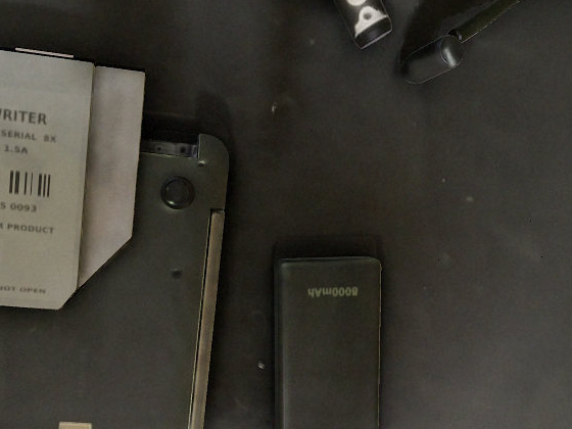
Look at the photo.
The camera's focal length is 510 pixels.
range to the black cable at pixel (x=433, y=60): 28.6 centimeters
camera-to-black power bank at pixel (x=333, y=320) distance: 29.7 centimeters
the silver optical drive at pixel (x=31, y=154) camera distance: 24.1 centimeters
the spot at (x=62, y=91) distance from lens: 24.5 centimeters
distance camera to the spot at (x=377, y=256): 32.1 centimeters
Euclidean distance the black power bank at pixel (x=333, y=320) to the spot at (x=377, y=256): 5.1 centimeters
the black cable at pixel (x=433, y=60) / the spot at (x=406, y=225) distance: 9.5 centimeters
